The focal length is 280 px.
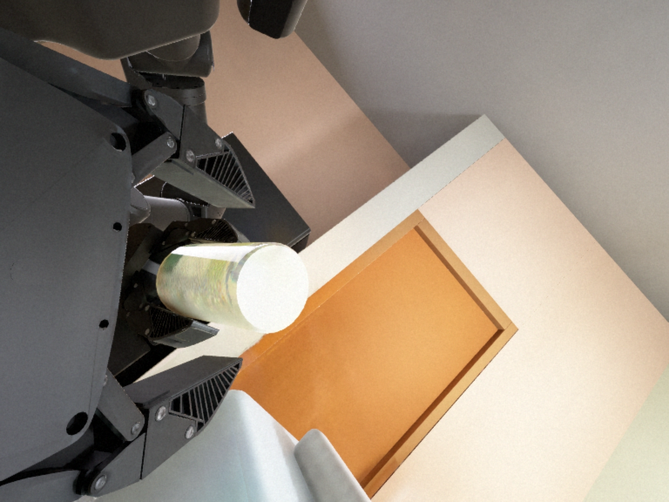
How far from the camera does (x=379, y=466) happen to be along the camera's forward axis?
37.38 inches

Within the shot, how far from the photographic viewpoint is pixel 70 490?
79 millimetres

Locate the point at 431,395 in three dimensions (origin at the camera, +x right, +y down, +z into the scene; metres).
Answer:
(0.368, 0.547, 1.049)

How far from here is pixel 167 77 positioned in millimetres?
507

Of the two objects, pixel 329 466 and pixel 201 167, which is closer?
pixel 201 167

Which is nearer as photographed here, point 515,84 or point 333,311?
point 333,311

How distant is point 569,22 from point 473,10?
35.9cm

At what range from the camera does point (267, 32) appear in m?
0.364

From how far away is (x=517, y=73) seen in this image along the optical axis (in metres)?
1.132

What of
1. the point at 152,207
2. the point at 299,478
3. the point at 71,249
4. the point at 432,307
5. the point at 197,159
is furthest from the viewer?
the point at 432,307

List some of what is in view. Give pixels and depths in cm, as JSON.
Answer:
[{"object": "pale yellow cup", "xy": [268, 273], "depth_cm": 16.5}]

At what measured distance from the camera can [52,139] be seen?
0.056 metres

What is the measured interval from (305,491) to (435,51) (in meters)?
1.694

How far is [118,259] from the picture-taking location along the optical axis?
2.80 inches

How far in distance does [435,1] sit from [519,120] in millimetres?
636

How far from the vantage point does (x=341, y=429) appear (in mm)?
971

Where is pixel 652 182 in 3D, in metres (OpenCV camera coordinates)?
(1.164, -0.250, 1.011)

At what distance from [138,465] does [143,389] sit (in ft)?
0.088
